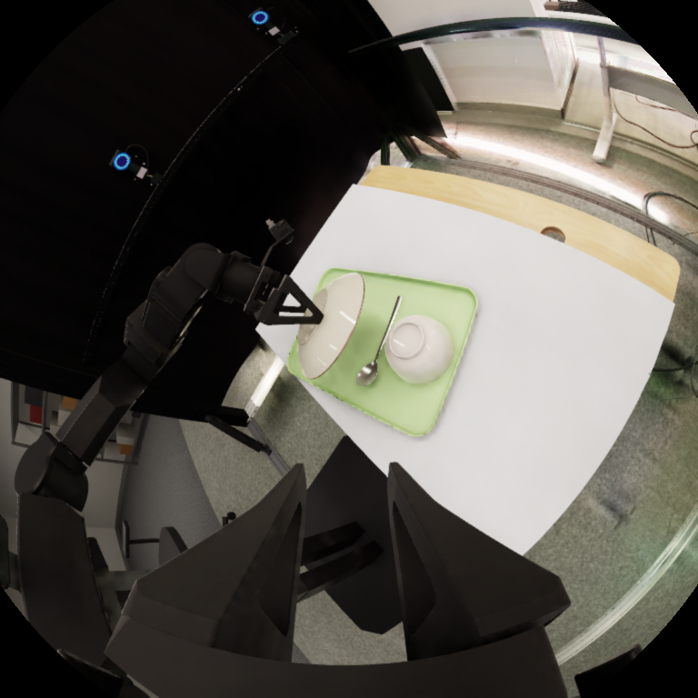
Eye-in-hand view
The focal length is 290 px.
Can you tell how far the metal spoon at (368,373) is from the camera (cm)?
About 53.2 cm.

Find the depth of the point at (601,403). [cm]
About 29.2 cm.

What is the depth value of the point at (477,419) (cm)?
About 40.0 cm.

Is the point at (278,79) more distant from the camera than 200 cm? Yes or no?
No.

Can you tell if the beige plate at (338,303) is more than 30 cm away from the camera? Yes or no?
Yes.

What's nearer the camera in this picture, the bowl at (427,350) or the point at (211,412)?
The bowl at (427,350).

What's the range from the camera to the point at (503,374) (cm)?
About 39.4 cm.

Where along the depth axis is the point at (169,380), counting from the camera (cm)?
About 145.8 cm.

